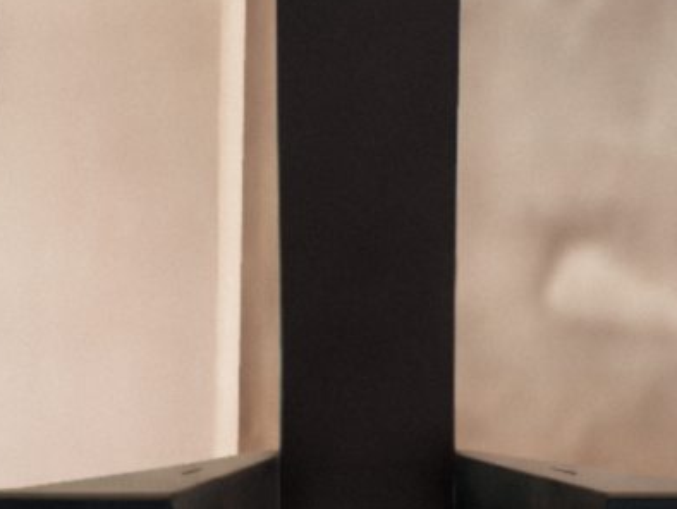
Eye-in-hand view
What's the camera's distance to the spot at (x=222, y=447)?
20.8 cm
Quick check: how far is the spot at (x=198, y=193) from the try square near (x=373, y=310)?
5.1 cm
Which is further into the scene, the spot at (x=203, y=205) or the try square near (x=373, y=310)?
the spot at (x=203, y=205)
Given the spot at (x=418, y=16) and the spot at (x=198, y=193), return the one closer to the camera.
the spot at (x=418, y=16)
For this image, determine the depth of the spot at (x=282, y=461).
16.3 cm
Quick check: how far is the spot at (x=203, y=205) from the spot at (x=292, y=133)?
4.1 cm
